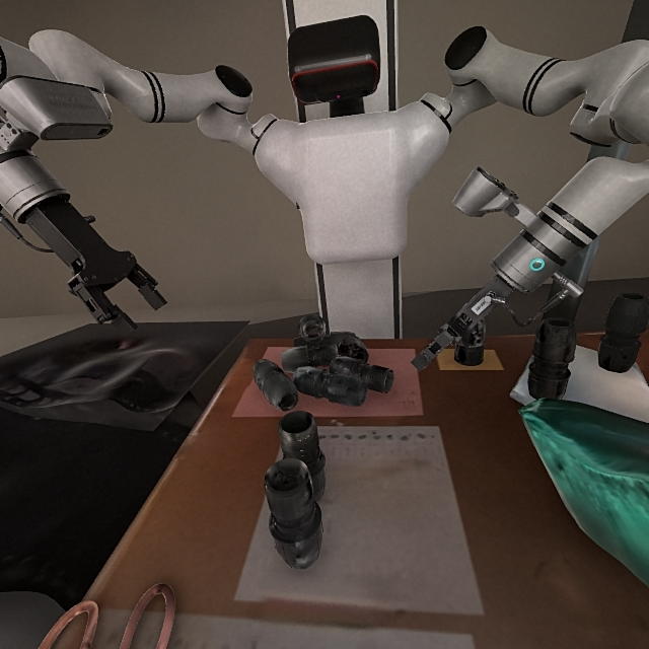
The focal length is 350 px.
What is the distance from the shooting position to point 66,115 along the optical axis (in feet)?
1.020

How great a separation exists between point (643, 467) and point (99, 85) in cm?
74.5

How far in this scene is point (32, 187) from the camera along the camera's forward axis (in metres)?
0.338

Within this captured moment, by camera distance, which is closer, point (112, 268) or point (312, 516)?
point (312, 516)

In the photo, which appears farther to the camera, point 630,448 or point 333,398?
point 333,398

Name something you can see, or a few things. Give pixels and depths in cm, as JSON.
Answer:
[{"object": "black pipe fitting", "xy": [298, 536], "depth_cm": 28.6}]

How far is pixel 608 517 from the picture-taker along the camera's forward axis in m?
0.262

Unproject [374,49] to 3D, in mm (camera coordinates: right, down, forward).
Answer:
(76, -415, 520)

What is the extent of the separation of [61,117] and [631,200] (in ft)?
1.682

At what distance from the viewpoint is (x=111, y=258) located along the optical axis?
39.5 centimetres

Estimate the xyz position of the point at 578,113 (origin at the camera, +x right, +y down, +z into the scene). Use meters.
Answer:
(0.342, -0.285, 0.465)

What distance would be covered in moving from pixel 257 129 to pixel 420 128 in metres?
0.297

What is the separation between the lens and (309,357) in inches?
23.07

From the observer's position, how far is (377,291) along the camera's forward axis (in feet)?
2.996

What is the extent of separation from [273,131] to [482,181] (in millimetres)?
448

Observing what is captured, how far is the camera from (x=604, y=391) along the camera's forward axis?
46.6cm

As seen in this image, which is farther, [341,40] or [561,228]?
[341,40]

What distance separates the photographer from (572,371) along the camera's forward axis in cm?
51.5
